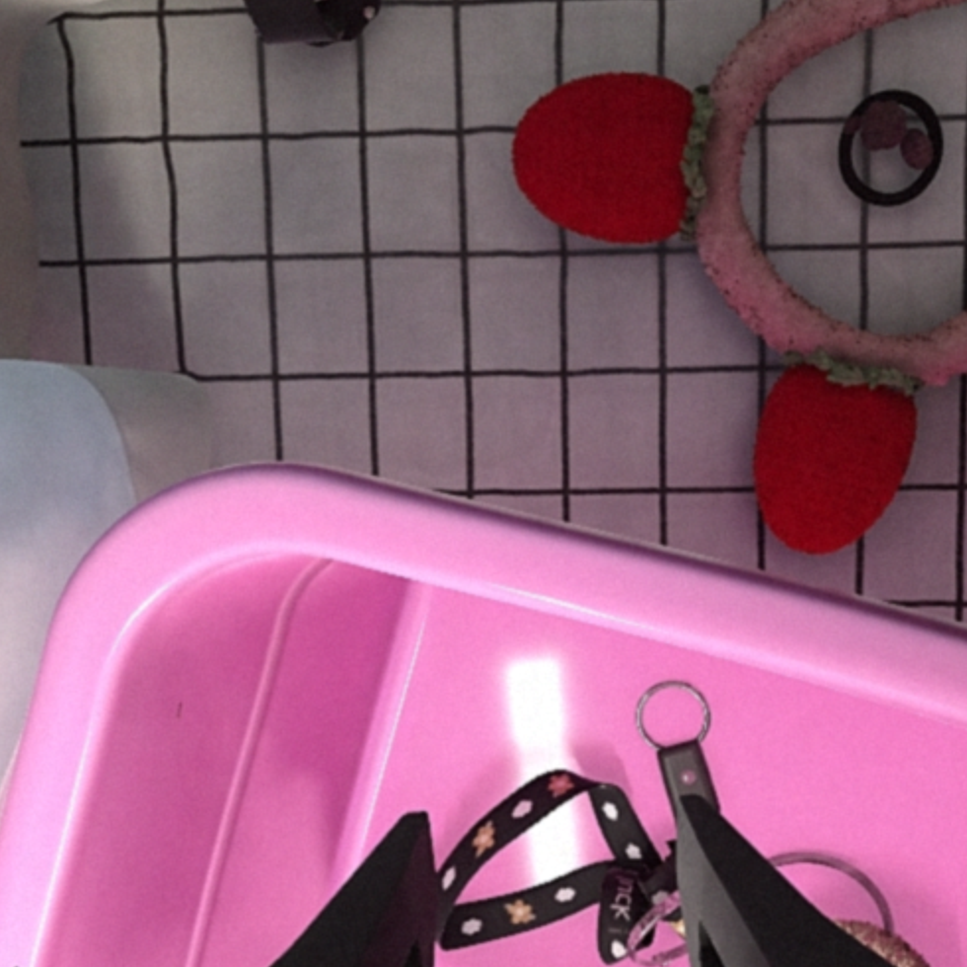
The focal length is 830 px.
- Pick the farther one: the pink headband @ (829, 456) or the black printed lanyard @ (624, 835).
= black printed lanyard
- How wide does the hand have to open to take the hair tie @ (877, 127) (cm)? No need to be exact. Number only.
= 4
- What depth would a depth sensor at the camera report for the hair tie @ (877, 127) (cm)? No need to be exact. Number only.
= 30
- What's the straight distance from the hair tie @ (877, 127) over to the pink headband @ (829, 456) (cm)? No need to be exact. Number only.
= 12
